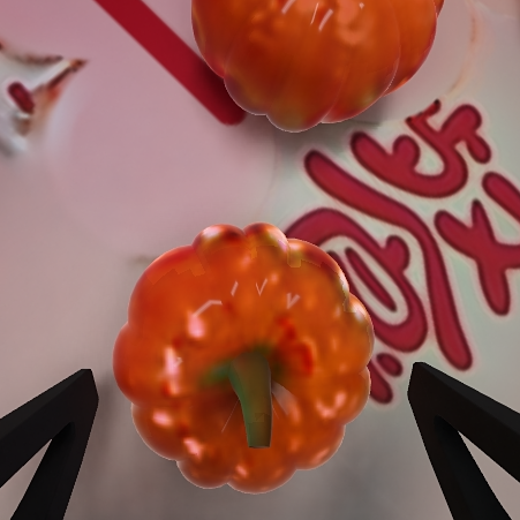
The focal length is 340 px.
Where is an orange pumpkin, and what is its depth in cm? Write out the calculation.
Position in the image: (220, 311)
Opposite edges: (176, 246), (311, 469)
Size in pixels = √((311 − 176)² + (469 − 246)²) = 261 px
Real size ≈ 7.3 cm
Depth = focal length × real size / size in pixels = 340 × 7.3 / 261 = 9.5 cm
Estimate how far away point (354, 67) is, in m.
0.105
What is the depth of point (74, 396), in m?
0.096
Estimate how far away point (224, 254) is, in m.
0.095
